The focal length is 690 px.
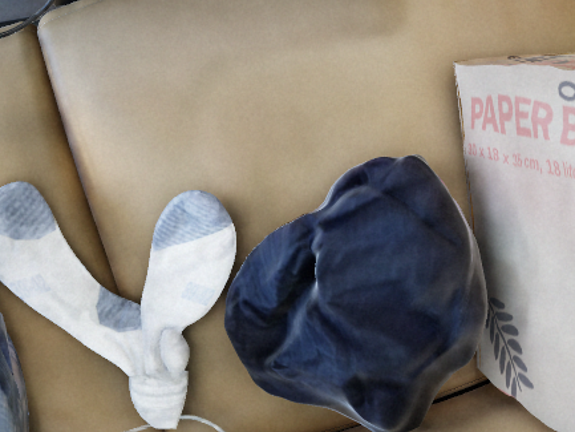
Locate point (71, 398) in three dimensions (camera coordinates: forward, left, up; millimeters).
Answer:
(653, 210, -186)

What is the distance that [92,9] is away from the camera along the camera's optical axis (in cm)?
62.6

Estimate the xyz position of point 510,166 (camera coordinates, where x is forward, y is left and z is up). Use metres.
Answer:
(0.577, -0.193, 0.038)

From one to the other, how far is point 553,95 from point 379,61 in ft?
0.616

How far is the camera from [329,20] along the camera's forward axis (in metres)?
0.631

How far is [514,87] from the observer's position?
1.778 feet

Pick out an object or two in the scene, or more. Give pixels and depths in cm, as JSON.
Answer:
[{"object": "dark navy cloth", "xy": [311, 332], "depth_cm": 58.0}, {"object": "white socks", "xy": [161, 376], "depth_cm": 65.3}]

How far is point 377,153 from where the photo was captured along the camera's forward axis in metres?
0.645

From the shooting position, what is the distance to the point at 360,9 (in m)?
0.633

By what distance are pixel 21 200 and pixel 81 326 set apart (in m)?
0.134

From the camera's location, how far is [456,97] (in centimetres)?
64.7

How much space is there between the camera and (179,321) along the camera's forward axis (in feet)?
2.134

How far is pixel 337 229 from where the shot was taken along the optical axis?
0.562 metres
